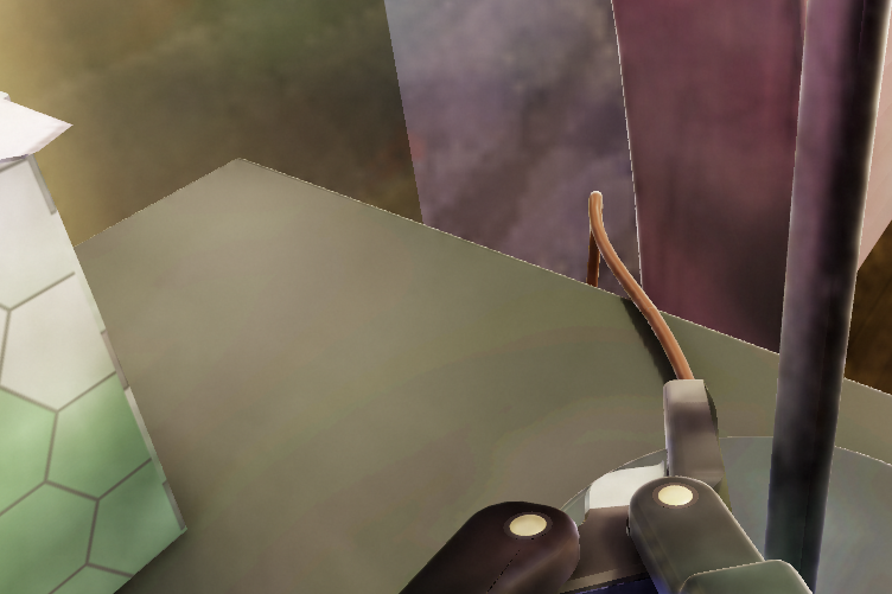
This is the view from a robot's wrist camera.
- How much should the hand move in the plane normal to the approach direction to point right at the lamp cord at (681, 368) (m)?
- Go 0.014 m left and 0.038 m down.
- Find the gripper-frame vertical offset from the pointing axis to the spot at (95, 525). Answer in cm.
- Move 5.2 cm down.
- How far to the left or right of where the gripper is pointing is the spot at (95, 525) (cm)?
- Best guess: 15.9 cm left.
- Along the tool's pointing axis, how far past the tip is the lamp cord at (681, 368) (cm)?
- Roughly 11.8 cm ahead of the tips.
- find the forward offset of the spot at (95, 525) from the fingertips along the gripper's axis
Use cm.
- 4.8 cm more.
